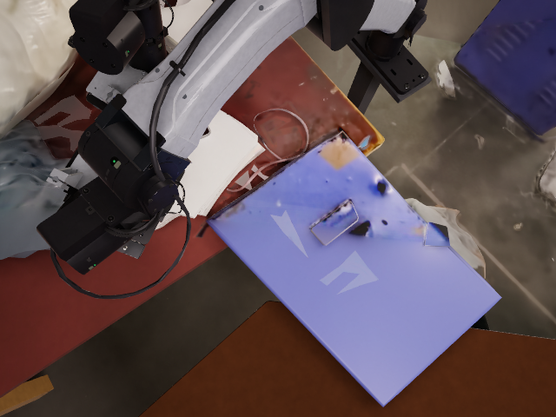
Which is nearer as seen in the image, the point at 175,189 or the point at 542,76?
the point at 175,189

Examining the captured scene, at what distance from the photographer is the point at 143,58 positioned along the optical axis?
458 mm

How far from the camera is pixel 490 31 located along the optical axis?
1.588 meters

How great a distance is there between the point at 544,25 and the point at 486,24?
24.3 centimetres

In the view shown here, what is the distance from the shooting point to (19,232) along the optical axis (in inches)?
20.57

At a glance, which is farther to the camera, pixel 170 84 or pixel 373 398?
pixel 373 398

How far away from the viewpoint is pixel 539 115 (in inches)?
66.08

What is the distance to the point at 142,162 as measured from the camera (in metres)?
0.271

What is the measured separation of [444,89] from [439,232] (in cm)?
156.6

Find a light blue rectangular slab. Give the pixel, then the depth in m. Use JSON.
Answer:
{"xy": [321, 199], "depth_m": 0.554}

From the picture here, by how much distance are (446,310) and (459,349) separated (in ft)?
0.224

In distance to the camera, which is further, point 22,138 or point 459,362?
point 22,138

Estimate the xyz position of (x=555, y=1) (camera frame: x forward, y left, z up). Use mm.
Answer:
(1327, -1110, 828)

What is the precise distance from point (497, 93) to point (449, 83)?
0.249 m

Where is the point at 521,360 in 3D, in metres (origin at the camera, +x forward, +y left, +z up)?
(0.521, -0.383, -0.238)

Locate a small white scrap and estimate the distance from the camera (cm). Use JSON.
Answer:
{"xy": [448, 82], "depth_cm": 180.1}

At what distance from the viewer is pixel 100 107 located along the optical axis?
462mm

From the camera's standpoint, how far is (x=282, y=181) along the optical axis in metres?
0.557

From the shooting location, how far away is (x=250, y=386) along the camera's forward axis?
50.3 centimetres
